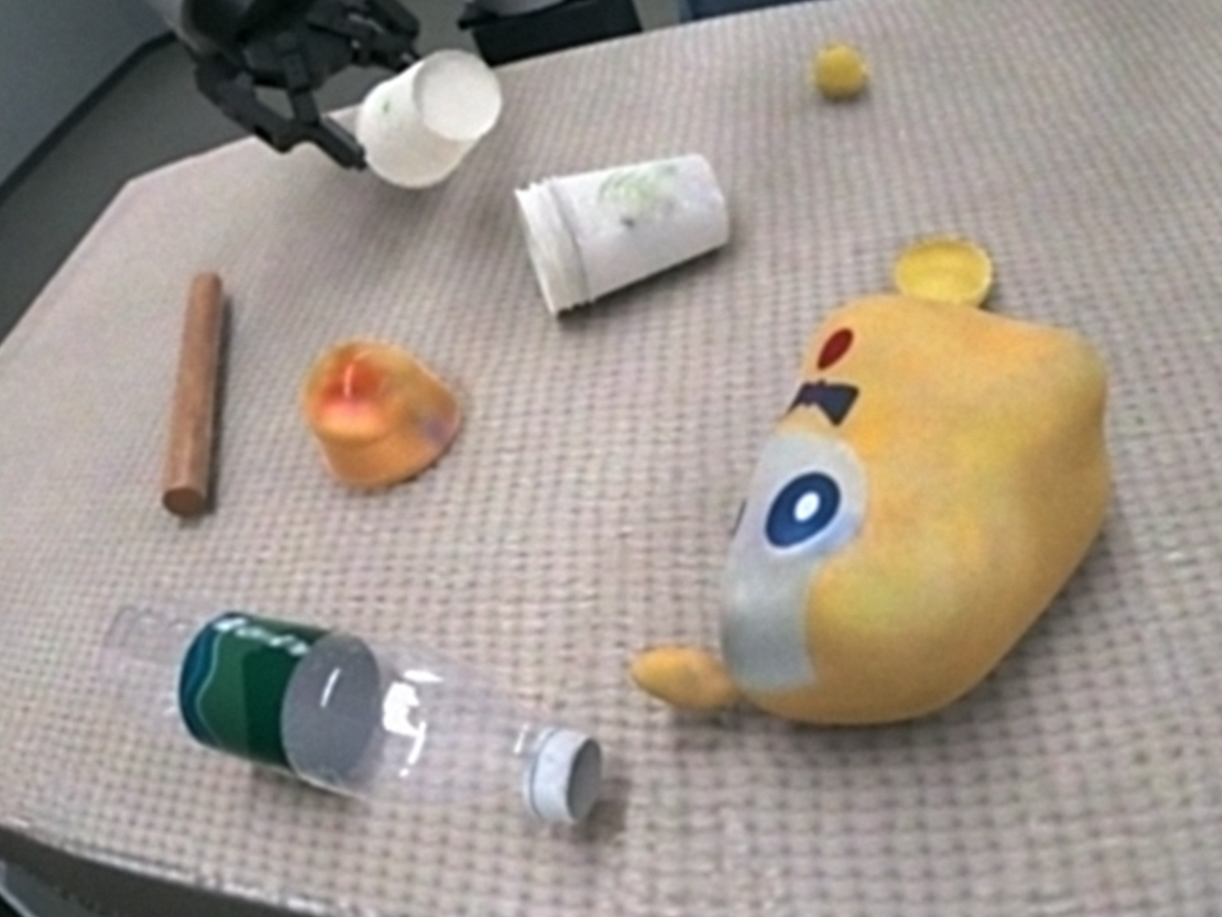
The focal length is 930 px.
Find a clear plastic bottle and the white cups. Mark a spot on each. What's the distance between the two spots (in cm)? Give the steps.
Clear plastic bottle: pixel (197, 662), depth ≈ 34.6 cm
White cups: pixel (628, 212), depth ≈ 46.3 cm
Difference in the image plane ≈ 27.5 cm
Depth difference = 46.3 - 34.6 = 11.7 cm
Total distance = √(difference in the image plane² + depth difference²) = √(27.5² + 11.7²) = 29.9 cm
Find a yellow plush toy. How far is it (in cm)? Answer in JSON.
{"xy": [951, 443], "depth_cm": 24.4}
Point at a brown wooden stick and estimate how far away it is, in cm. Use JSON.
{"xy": [193, 398], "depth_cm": 55.7}
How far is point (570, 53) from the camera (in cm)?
77.2
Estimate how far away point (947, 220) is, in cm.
44.5
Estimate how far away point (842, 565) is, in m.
0.239
